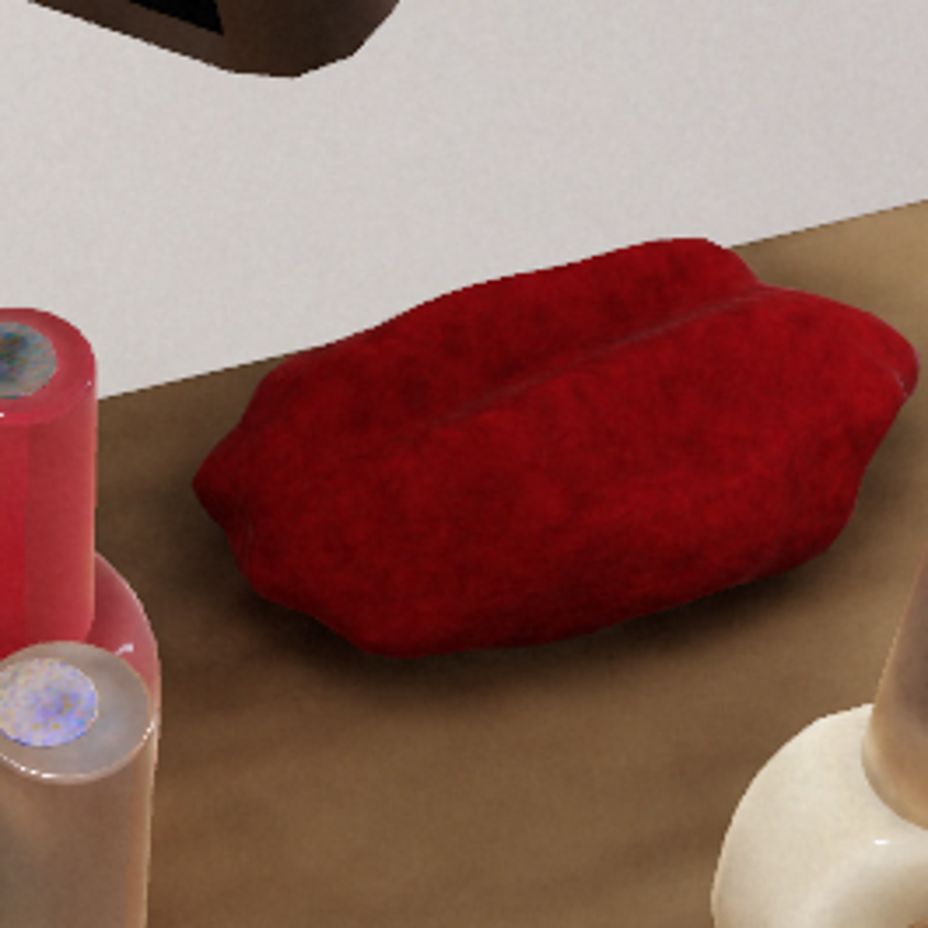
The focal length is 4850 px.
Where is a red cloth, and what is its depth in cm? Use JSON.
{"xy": [572, 485], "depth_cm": 48.8}
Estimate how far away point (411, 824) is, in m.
0.482
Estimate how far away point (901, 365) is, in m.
0.509
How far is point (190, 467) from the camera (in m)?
0.514
